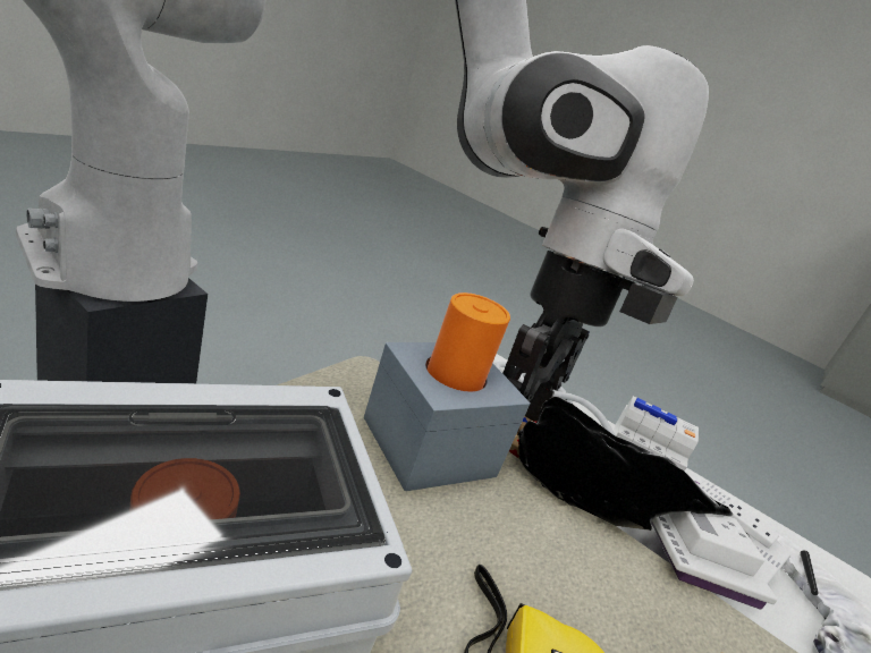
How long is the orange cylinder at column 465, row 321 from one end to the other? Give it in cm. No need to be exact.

8 cm

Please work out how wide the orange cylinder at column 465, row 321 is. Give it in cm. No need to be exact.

5 cm

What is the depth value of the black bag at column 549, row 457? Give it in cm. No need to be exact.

48 cm

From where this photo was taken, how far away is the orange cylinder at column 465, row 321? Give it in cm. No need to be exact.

42 cm

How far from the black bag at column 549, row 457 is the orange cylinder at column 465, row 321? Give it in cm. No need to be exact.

15 cm

